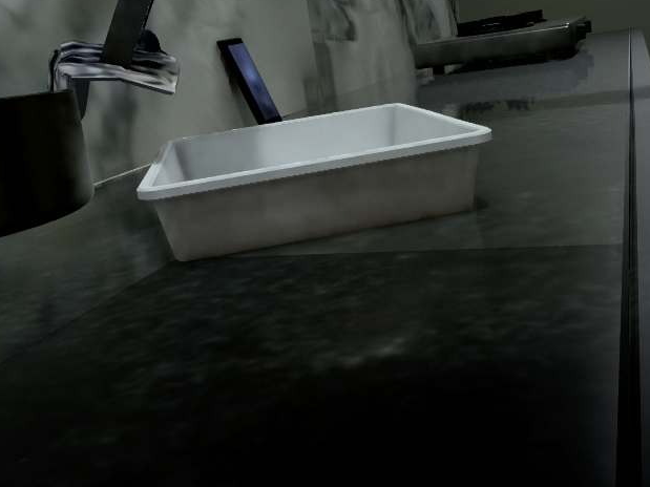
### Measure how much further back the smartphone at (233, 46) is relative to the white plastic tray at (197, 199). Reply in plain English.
The distance from the camera to the smartphone at (233, 46) exceeds that to the white plastic tray at (197, 199) by 0.738 m.

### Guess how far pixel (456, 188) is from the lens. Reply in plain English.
From the lens, pixel (456, 188) is about 0.514 m away.

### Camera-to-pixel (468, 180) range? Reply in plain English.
Seen from the camera, pixel (468, 180) lies at a depth of 0.513 m.

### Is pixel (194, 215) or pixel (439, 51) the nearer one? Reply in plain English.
Of pixel (194, 215) and pixel (439, 51), nearest the camera position is pixel (194, 215).

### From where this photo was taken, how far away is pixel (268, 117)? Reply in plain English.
Pixel (268, 117) has a depth from the camera of 1.239 m.

